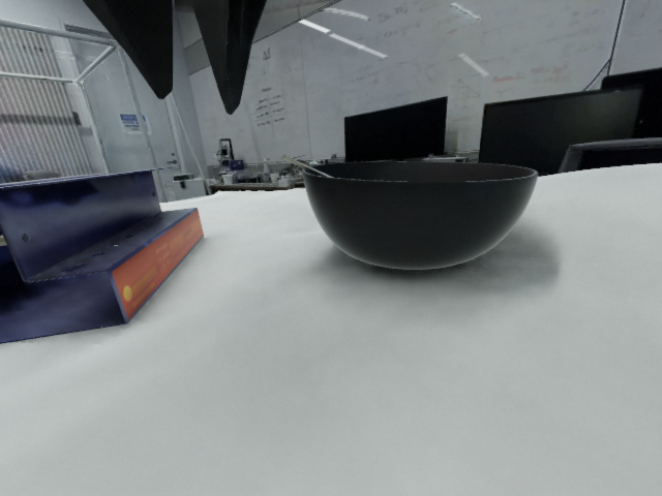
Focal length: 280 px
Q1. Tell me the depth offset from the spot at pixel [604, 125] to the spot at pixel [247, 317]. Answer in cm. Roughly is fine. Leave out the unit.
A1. -106

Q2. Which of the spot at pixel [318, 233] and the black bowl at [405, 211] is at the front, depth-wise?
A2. black bowl at [405, 211]

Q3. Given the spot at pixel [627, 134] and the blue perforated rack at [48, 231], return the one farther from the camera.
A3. spot at pixel [627, 134]

